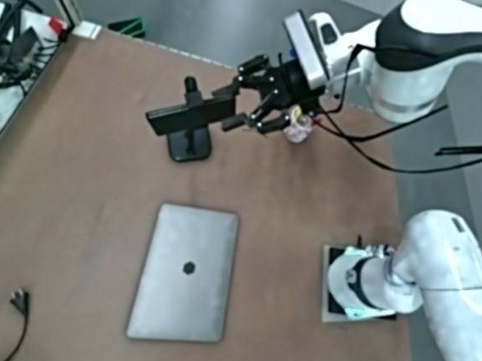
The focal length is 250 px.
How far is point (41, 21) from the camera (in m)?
0.82
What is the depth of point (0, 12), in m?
0.80
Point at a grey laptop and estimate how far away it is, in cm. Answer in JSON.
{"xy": [178, 263], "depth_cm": 64.5}
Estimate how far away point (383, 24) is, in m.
0.31
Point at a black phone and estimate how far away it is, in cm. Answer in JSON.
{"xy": [177, 123], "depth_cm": 46.1}
